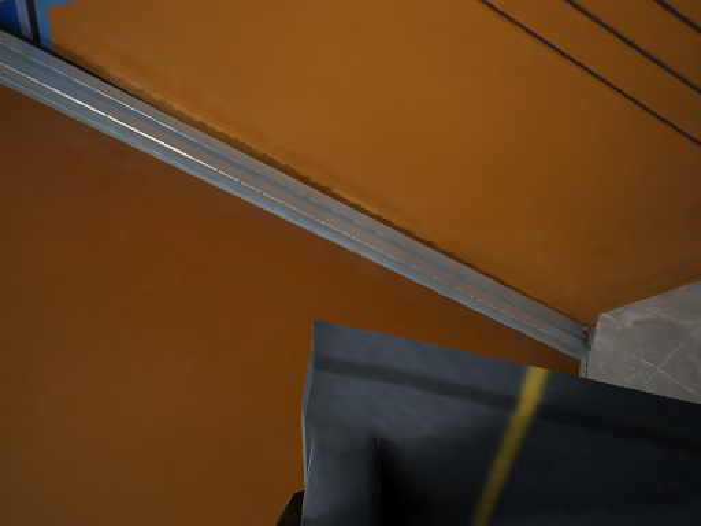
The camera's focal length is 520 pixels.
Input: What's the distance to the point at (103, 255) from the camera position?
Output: about 57.6 cm
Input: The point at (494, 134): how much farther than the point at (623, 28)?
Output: about 12.7 cm
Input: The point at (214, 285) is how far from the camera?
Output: about 61.2 cm
